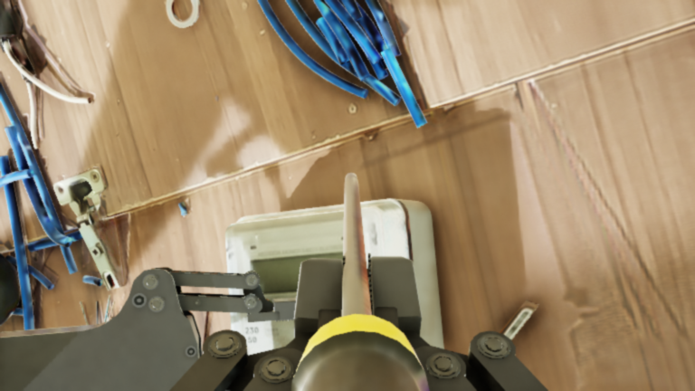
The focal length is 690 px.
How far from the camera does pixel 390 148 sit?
370 millimetres

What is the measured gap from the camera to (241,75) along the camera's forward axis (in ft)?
1.271

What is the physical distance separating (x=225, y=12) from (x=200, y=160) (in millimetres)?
88

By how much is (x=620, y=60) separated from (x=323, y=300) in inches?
9.81

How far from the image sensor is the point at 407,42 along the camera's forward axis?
345 millimetres

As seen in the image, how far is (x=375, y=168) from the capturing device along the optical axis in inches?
14.73

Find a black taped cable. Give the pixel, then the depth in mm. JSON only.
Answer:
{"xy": [20, 59], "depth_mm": 443}

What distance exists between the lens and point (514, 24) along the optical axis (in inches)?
12.69

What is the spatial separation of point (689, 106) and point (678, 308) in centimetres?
9.0

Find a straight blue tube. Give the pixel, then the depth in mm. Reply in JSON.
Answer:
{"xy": [18, 224], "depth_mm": 479}

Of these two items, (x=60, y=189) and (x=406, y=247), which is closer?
(x=406, y=247)

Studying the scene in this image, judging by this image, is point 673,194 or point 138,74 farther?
point 138,74

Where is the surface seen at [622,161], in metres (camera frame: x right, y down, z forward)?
(0.127, -0.016, 0.317)

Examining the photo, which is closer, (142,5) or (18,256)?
(142,5)

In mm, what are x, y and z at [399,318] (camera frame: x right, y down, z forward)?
(9, 21, 120)

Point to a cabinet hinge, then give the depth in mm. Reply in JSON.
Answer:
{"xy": [75, 195], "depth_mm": 455}

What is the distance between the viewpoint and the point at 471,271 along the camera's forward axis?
1.139 ft

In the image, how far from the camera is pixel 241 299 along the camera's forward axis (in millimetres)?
306

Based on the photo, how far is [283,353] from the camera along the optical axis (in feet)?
0.371

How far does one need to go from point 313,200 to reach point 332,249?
0.069 meters
